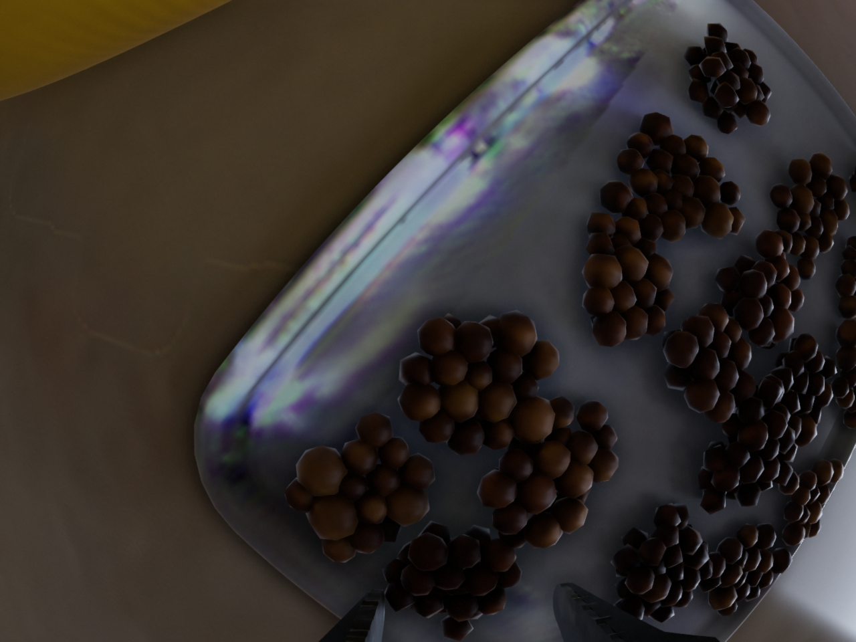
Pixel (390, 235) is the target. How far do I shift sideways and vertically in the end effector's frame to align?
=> 15 millimeters left, 70 millimeters up
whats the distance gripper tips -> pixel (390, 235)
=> 72 millimeters
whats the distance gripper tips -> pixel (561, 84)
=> 110 millimeters
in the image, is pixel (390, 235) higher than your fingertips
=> yes
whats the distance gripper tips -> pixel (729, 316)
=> 80 millimeters
